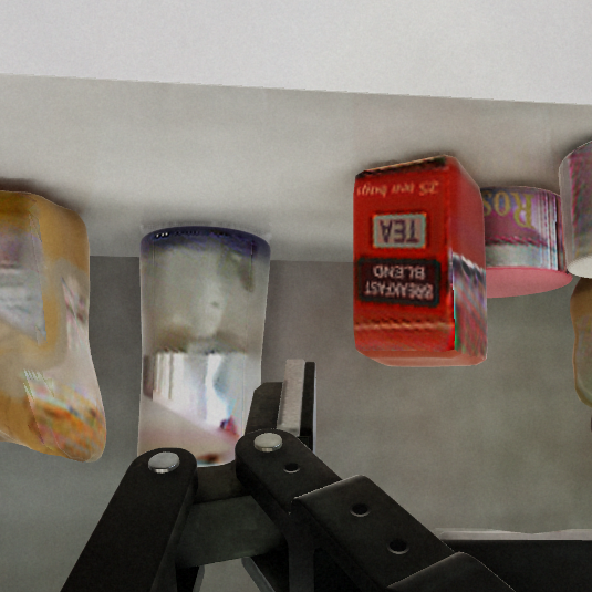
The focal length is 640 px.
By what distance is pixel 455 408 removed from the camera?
0.362m

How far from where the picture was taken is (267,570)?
11.6cm

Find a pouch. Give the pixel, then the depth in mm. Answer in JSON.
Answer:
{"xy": [22, 380], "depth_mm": 220}

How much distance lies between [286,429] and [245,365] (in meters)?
0.175

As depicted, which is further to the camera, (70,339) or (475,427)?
(475,427)

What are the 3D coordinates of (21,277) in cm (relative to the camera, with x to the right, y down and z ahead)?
(-9.6, -0.7, 22.8)

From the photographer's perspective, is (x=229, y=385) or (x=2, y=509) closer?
(x=229, y=385)

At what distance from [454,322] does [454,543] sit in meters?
0.112

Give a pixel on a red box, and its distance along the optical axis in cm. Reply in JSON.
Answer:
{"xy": [411, 249], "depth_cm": 21.0}

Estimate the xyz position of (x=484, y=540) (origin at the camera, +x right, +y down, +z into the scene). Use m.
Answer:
(0.029, 0.037, 0.095)

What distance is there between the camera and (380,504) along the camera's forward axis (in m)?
0.093

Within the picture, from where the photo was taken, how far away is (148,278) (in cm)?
30.6

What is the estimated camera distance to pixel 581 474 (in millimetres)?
360

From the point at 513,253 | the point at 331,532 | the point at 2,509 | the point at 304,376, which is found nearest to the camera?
the point at 331,532

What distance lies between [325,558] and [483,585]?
27mm

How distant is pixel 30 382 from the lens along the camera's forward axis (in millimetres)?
222

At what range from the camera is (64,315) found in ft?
0.779

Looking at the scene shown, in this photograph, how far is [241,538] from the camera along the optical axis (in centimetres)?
11.7

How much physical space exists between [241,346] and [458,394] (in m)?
0.139
